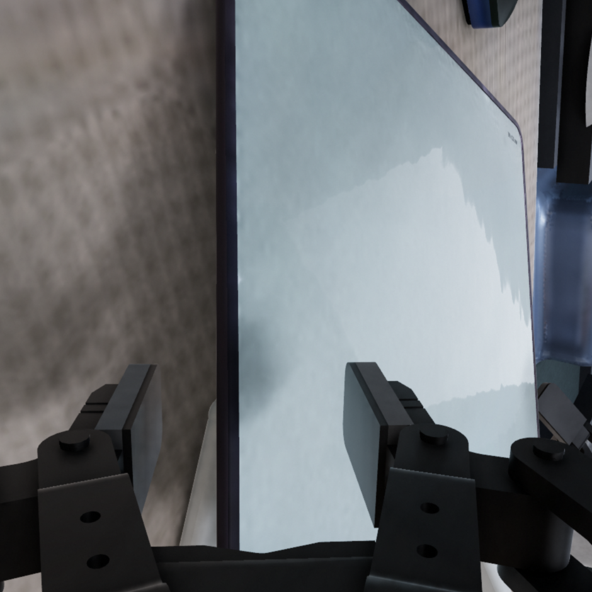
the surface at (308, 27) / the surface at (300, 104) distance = 2.8 centimetres
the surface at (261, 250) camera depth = 16.8 centimetres
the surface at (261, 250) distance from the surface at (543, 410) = 29.9 centimetres
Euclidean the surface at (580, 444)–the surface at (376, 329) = 26.0 centimetres
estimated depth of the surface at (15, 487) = 10.3 centimetres
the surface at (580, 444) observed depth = 41.1 centimetres
